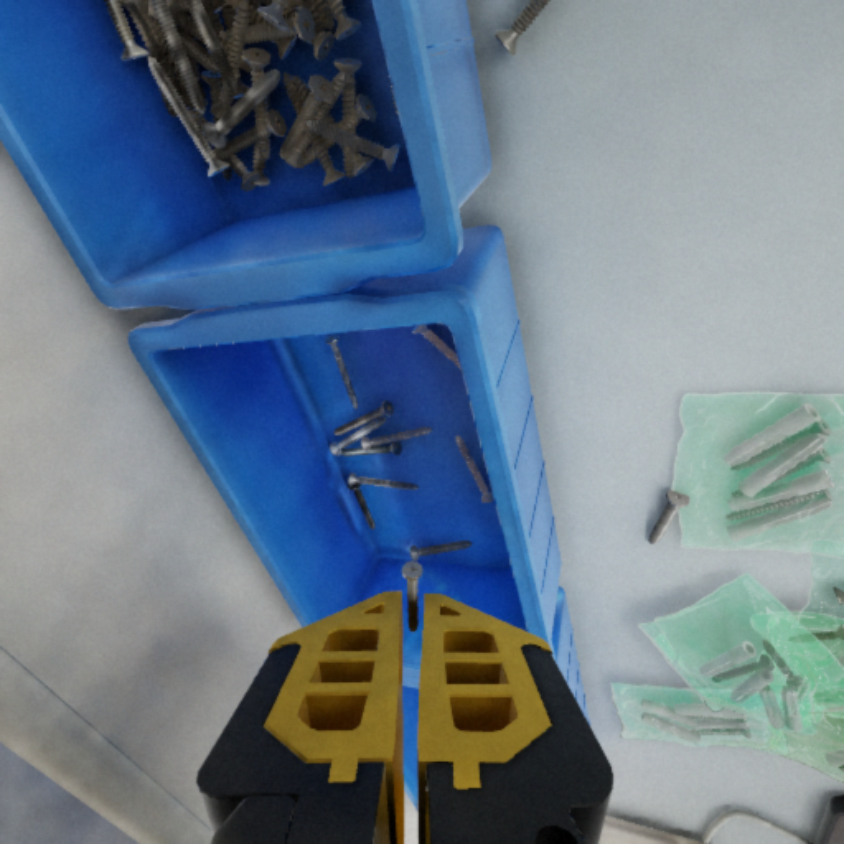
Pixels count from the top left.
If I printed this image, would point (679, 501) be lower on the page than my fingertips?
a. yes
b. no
b.
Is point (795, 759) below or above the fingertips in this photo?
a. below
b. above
a.
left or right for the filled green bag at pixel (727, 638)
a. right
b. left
a.
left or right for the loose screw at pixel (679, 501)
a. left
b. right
b.
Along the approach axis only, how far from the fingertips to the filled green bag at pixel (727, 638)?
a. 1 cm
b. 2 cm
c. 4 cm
c.
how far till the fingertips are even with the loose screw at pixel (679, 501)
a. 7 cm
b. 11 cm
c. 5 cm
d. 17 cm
c.
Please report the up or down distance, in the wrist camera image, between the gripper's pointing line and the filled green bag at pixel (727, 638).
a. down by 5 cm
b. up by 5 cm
a.
